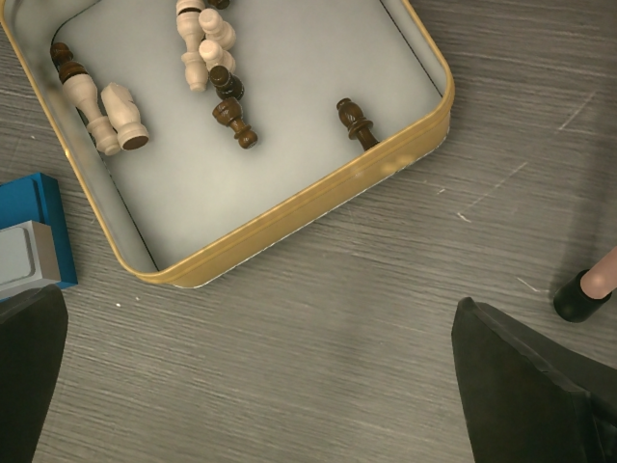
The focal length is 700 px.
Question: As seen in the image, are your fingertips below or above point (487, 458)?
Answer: Above.

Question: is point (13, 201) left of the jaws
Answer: Yes.

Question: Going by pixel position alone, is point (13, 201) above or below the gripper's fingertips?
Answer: Above.

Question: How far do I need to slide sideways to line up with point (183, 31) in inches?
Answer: Left 2.2 in.

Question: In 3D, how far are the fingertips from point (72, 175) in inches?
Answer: 11.8 in.

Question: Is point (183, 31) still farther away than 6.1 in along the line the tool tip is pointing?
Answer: Yes.

